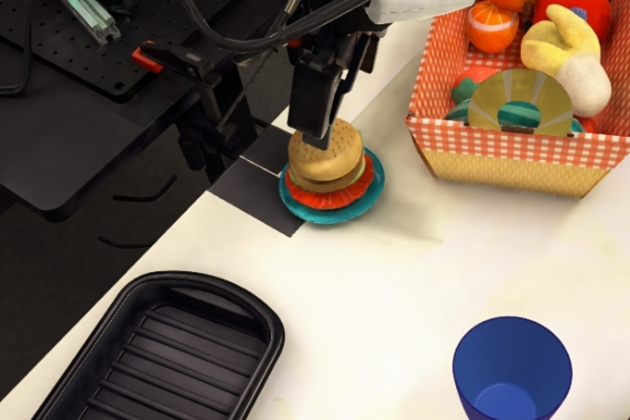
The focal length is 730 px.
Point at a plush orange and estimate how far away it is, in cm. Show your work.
Pixel: (484, 23)
Endpoints: (466, 17), (514, 38)
Apparent size = sqrt((514 - 466)**2 + (38 - 17)**2) = 52 px
Real size ~ 5.3 cm
Distance = focal length * real size / apparent size = 730 * 5.3 / 52 = 74.4 cm
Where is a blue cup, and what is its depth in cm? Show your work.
Pixel: (509, 403)
Endpoints: (461, 402), (566, 349)
Apparent size = sqrt((566 - 461)**2 + (402 - 349)**2) = 118 px
Real size ~ 8.0 cm
Distance = focal length * real size / apparent size = 730 * 8.0 / 118 = 49.5 cm
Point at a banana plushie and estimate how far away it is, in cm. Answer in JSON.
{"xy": [566, 42], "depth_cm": 62.2}
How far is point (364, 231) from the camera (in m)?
0.651
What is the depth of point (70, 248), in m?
1.684
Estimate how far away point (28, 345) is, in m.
1.549
